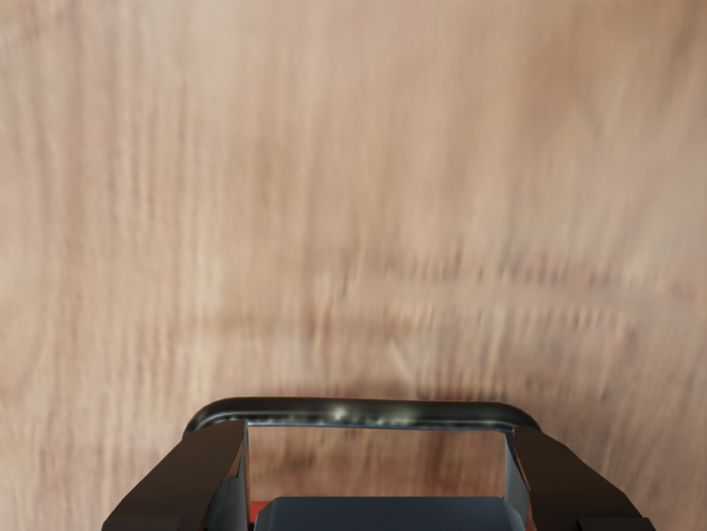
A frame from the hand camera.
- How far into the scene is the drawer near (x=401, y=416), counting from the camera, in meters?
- That's 0.186 m.
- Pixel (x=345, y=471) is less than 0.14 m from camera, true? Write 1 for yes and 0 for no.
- 0
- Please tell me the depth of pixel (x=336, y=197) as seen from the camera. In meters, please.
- That's 0.206 m.
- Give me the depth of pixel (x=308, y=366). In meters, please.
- That's 0.225 m.
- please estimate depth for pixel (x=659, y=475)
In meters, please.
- Pixel (x=659, y=475) sits about 0.240 m away.
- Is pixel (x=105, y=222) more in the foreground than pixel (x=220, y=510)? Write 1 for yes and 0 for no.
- 0
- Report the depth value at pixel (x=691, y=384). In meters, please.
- Somewhere near 0.228 m.
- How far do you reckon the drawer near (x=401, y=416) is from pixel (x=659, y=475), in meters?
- Just about 0.114 m.
